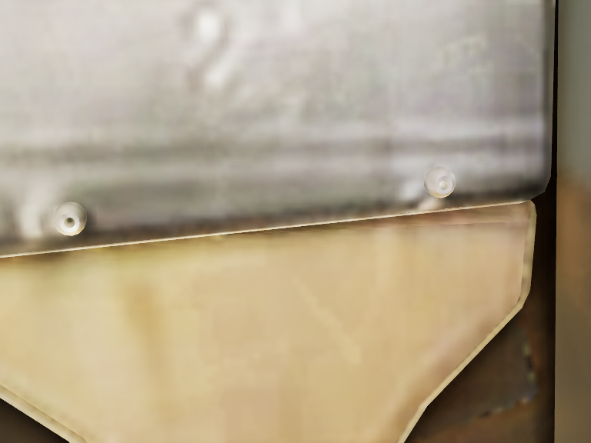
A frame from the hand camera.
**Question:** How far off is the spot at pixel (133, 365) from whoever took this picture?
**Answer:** 90 millimetres

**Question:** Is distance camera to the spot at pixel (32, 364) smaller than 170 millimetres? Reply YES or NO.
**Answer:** YES

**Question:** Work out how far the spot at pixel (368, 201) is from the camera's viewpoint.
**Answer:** 87 millimetres

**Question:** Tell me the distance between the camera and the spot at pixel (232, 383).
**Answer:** 93 millimetres

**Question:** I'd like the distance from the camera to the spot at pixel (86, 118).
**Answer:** 80 millimetres

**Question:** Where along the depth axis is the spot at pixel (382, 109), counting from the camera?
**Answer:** 85 millimetres

